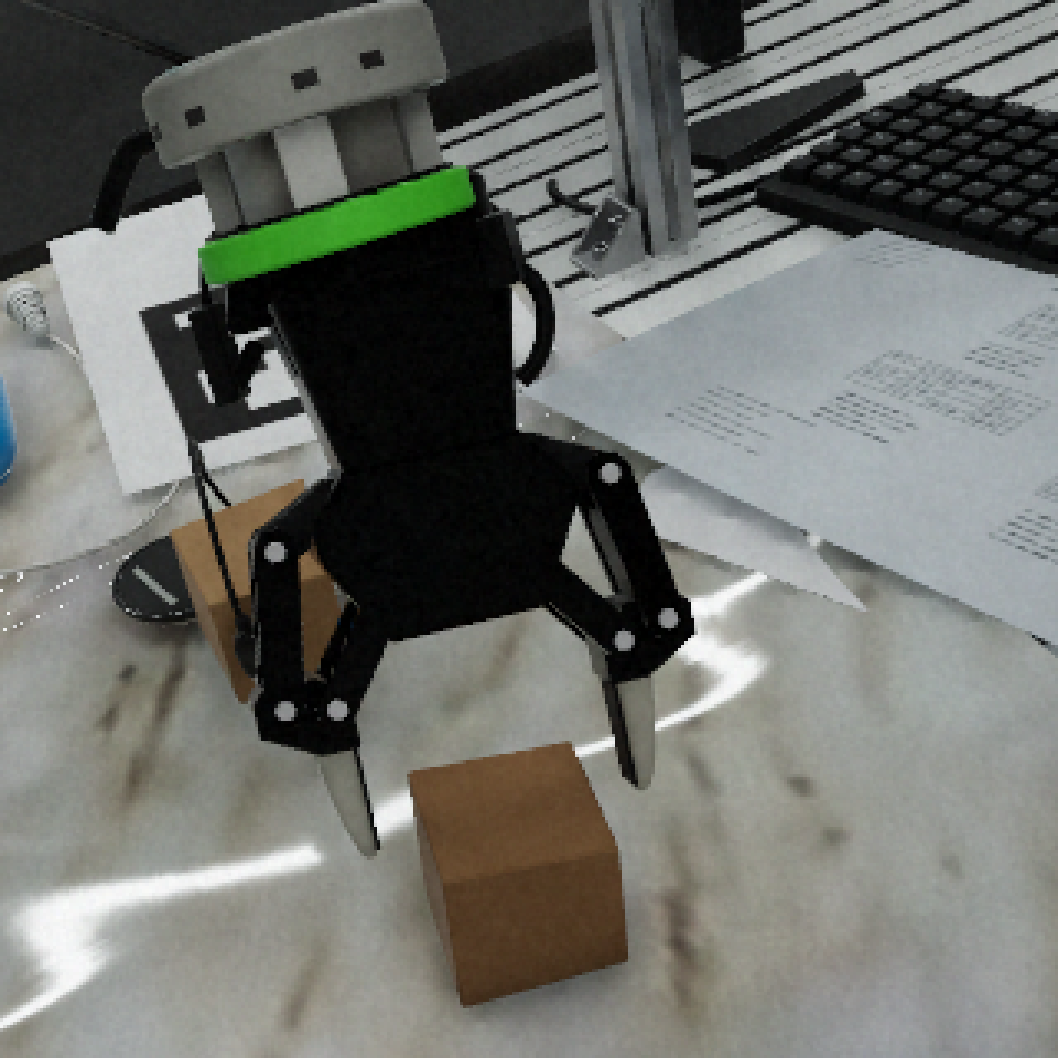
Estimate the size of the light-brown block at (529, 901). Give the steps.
True size ≈ 7.6 cm
Endpoints: (493, 754), (550, 985)
Size in pixels = √((550 − 493)² + (985 − 754)²) = 238 px
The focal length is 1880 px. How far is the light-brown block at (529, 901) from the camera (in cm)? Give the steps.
Distance from the camera = focal length × true size ÷ size in pixels = 1880 × 7.6 ÷ 238 = 60.0 cm
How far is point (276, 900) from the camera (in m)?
0.67
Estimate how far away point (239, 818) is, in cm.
70.7
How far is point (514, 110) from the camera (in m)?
1.17
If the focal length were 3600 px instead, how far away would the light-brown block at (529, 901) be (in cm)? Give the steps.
Distance from the camera = focal length × true size ÷ size in pixels = 3600 × 7.6 ÷ 238 = 115.0 cm
